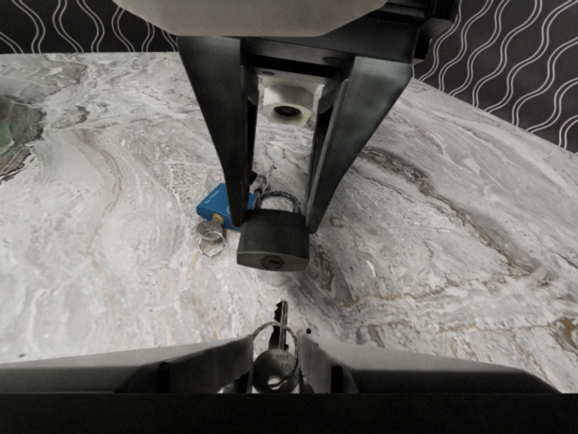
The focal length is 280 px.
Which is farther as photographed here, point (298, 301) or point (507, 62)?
point (507, 62)

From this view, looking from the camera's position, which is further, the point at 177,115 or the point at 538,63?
the point at 538,63

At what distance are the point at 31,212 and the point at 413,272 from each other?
287mm

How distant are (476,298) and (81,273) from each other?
0.270m

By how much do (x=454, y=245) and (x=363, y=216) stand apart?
0.081m

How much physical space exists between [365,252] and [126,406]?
0.213 meters

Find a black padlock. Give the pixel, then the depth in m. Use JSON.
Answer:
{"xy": [271, 250], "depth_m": 0.120}

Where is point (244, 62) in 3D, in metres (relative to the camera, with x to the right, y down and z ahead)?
(-0.016, -0.056, 0.100)

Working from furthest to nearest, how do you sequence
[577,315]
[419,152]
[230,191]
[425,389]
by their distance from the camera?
1. [419,152]
2. [577,315]
3. [230,191]
4. [425,389]

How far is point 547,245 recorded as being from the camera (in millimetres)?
261

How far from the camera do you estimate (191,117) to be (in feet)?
1.106

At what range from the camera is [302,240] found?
5.07 inches

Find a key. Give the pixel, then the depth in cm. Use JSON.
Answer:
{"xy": [283, 362], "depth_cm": 9.8}

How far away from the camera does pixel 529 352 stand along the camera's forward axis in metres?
0.180

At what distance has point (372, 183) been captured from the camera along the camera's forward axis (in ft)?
0.958

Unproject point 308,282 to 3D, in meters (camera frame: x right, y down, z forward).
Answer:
(0.014, 0.045, 0.193)

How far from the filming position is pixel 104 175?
240 mm

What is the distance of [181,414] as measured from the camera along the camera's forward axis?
2.1 cm

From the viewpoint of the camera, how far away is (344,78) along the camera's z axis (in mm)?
103
